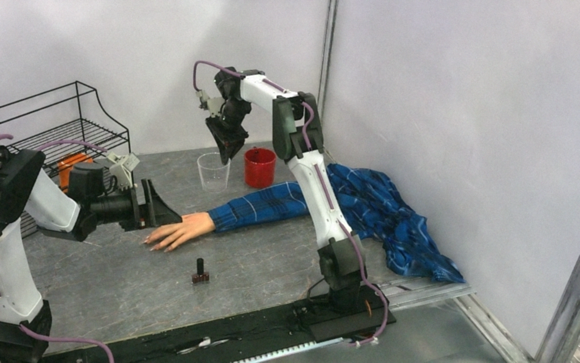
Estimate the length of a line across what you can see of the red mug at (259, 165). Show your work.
Physical size ~ 11.6 cm
Edges: (259, 148), (259, 188)
Size in the image = 188 - 148 = 40 px
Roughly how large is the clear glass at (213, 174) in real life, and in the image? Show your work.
Physical size ~ 10.9 cm
Edges: (213, 152), (213, 192)
Size in the image = 192 - 152 = 40 px
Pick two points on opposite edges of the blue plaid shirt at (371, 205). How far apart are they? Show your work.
Physical size ~ 41.3 cm
Edges: (332, 163), (443, 281)
Size in the image = sqrt((443 - 332)**2 + (281 - 163)**2) = 162 px
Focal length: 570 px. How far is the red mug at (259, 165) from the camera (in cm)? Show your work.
Depth = focal length * physical size / size in the image = 570 * 11.6 / 40 = 165.3 cm
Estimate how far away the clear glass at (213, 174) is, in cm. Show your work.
Depth = focal length * physical size / size in the image = 570 * 10.9 / 40 = 155.3 cm
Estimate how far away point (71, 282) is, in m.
1.214
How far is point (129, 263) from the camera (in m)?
1.279
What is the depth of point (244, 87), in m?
1.308
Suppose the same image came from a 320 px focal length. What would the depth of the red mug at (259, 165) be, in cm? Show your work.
Depth = focal length * physical size / size in the image = 320 * 11.6 / 40 = 92.8 cm
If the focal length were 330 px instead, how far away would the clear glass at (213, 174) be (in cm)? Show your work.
Depth = focal length * physical size / size in the image = 330 * 10.9 / 40 = 89.9 cm
